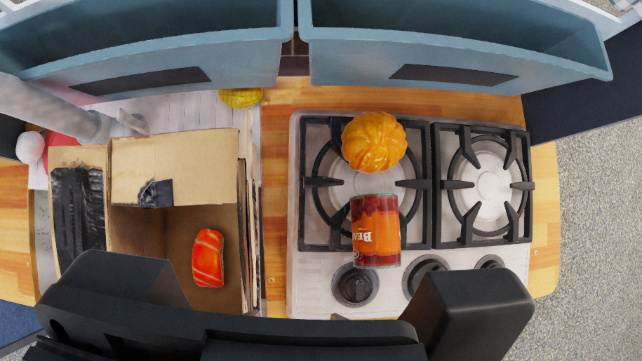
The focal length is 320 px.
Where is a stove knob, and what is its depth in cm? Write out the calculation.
Pixel: (354, 286)
Opposite edges: (338, 285), (373, 285)
Size in the image = 373 − 338 = 35 px
Physical size ≈ 3.5 cm
Distance from the camera = focal length × physical size / size in the image = 320 × 3.5 / 35 = 32.0 cm
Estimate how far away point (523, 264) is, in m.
0.323
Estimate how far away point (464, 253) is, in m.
0.323
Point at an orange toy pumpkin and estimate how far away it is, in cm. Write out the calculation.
Pixel: (379, 129)
Opposite edges: (366, 112), (379, 171)
Size in the image = √((379 − 366)² + (171 − 112)²) = 60 px
Physical size ≈ 5.5 cm
Distance from the camera = focal length × physical size / size in the image = 320 × 5.5 / 60 = 29.3 cm
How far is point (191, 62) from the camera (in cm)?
20.5
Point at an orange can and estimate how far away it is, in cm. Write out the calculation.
Pixel: (380, 213)
Opposite edges: (373, 193), (377, 269)
Size in the image = √((377 − 373)² + (269 − 193)²) = 76 px
Physical size ≈ 6.4 cm
Distance from the camera = focal length × physical size / size in the image = 320 × 6.4 / 76 = 26.9 cm
